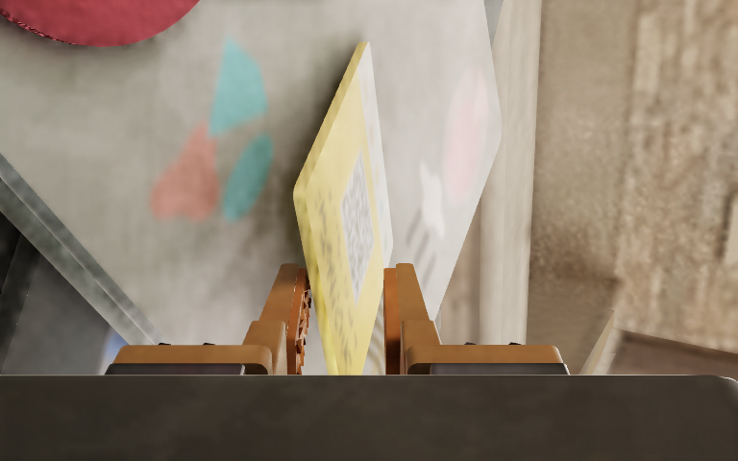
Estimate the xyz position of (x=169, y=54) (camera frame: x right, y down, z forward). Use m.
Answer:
(-0.042, -0.037, 0.174)

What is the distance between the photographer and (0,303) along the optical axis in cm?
17.6

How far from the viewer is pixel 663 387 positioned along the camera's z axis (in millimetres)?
130

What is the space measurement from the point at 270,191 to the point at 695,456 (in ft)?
0.438

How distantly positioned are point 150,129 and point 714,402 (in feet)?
0.387

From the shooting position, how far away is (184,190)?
18.6cm

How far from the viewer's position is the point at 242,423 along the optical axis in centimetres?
12.1

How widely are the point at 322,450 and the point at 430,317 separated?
24.0 centimetres

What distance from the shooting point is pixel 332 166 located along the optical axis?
0.681 ft

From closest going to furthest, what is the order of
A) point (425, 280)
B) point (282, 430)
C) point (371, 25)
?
point (282, 430), point (371, 25), point (425, 280)

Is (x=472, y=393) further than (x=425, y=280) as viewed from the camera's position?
No

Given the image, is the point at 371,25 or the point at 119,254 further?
the point at 371,25

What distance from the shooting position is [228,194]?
0.202 meters

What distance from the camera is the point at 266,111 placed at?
21.1 cm

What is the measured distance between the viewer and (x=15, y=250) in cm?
17.9

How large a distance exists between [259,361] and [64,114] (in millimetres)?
57

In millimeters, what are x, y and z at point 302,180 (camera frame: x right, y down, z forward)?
(-15, -11, 187)

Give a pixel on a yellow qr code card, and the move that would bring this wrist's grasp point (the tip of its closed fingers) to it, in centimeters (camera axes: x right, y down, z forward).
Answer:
[339,245], offset (-0.2, -1.1, 0.6)
